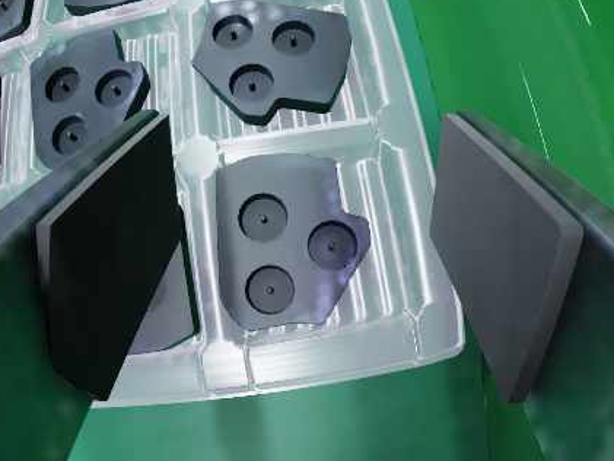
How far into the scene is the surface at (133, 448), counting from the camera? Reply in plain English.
Looks like 122 millimetres.

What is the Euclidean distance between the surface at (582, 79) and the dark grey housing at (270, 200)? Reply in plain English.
It comes to 124 millimetres.

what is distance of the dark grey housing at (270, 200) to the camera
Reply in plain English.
129 millimetres.

